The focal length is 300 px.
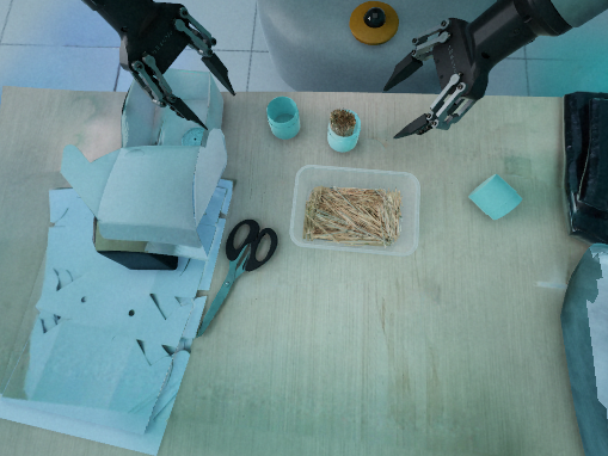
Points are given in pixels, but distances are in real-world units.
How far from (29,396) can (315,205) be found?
52.2 centimetres

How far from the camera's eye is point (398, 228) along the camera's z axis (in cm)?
46.3

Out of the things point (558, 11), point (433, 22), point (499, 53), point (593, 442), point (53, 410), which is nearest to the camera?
point (558, 11)

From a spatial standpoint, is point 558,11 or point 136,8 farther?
point 136,8

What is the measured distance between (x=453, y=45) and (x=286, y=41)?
42.3cm

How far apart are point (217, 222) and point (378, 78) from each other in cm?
45.2

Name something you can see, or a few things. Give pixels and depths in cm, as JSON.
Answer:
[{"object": "box blank", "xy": [94, 328], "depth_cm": 47.6}, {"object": "clear plastic container", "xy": [403, 247], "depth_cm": 44.8}, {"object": "blue round toothpick holder", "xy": [339, 143], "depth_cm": 48.2}]

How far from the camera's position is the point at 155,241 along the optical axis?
0.40m

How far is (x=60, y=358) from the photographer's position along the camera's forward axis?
1.551ft

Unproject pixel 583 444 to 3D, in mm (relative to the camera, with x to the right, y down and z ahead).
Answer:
(389, 301, 415)

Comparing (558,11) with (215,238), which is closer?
(558,11)

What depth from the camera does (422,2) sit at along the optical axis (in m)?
0.58

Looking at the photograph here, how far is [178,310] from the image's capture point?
0.48 metres

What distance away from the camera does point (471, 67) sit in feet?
0.99

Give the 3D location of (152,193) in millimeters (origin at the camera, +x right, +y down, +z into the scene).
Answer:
(-207, -47, 415)

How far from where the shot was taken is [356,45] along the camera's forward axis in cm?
58.9

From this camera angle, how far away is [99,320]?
0.48m

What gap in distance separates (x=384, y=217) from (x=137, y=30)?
14.98 inches
